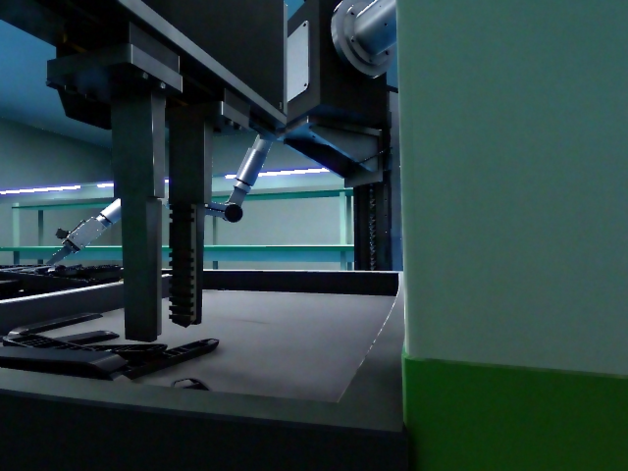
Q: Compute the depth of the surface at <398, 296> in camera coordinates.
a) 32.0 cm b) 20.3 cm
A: b)
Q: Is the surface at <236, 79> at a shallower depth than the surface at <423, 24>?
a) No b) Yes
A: a)
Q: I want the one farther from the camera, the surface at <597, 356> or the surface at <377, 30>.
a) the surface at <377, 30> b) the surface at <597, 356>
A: a)
